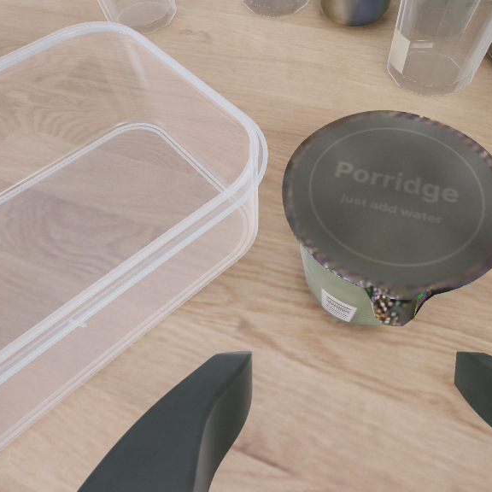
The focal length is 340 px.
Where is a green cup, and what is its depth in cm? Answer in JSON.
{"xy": [427, 221], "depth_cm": 13.2}
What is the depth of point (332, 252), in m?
0.128
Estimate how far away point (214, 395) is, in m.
0.092
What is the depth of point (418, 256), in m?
0.125
